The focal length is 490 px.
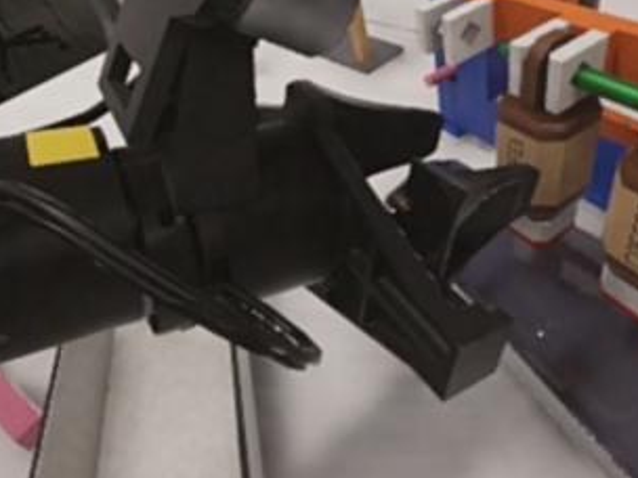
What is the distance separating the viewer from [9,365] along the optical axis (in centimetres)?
36.0

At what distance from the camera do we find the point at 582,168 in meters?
0.217

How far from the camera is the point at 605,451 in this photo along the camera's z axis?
8.18 inches

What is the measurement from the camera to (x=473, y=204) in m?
0.150

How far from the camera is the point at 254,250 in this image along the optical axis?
0.455ft

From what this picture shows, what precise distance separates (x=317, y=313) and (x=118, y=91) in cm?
21.8

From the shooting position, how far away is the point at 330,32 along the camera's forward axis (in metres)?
0.101

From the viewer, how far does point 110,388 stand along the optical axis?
0.319 meters

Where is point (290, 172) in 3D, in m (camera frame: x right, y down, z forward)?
(-0.007, -0.021, 0.143)

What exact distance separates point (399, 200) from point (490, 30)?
142mm

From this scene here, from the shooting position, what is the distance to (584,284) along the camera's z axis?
0.908 ft

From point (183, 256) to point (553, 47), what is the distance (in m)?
0.163

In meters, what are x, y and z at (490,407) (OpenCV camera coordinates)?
(0.091, 0.084, 0.256)

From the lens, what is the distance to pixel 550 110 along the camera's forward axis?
19.3 centimetres

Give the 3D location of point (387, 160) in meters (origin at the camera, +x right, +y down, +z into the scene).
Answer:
(0.034, -0.038, 0.222)

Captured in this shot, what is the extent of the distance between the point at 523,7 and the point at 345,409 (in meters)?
0.227

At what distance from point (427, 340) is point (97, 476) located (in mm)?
233
